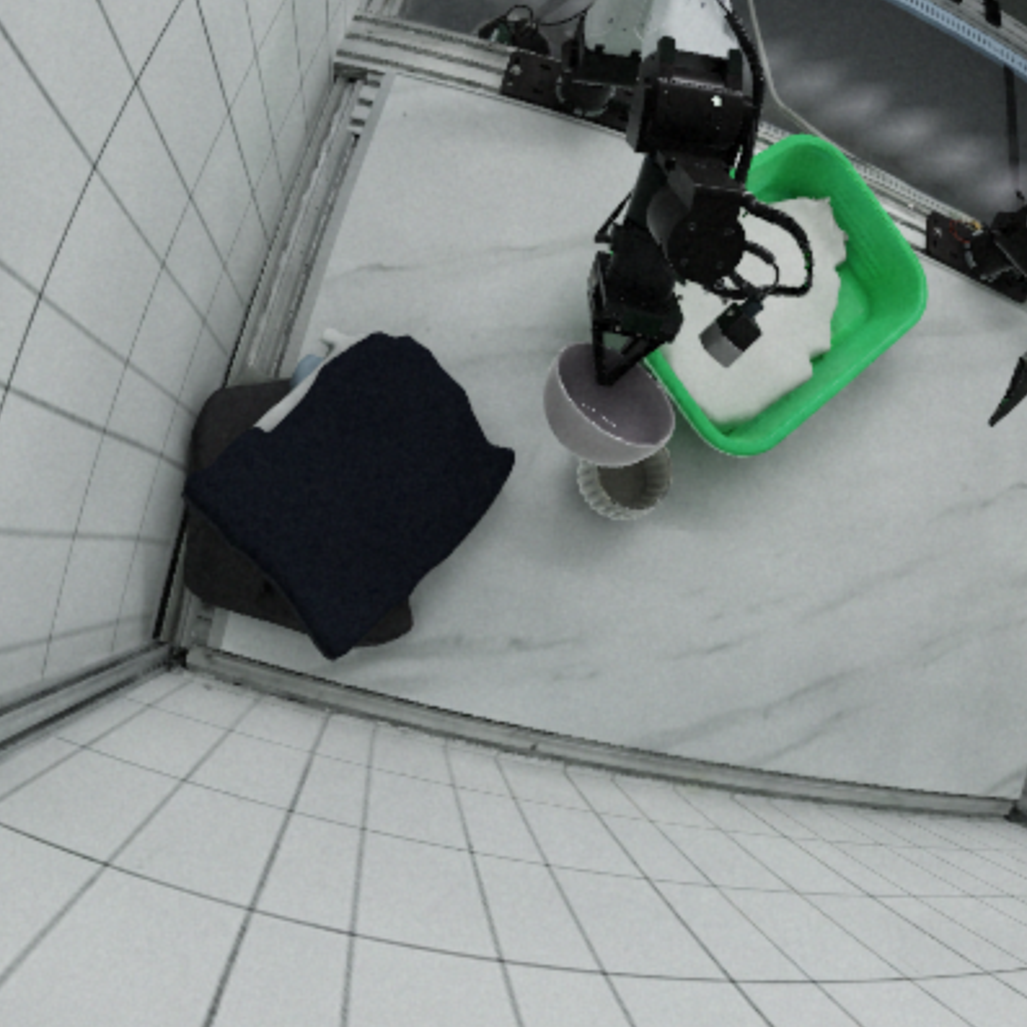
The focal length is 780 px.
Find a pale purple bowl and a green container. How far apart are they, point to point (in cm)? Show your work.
Pale purple bowl: at (598, 435), depth ~ 59.0 cm
Green container: at (875, 280), depth ~ 87.4 cm
Offset in the image plane ~ 44.9 cm
Depth offset = 87.4 - 59.0 = 28.4 cm
Total distance = sqrt(offset in the image plane**2 + depth offset**2) = sqrt(44.9**2 + 28.4**2) = 53.1 cm
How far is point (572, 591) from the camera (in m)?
0.831
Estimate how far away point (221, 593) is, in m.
0.763
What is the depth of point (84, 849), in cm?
33.5
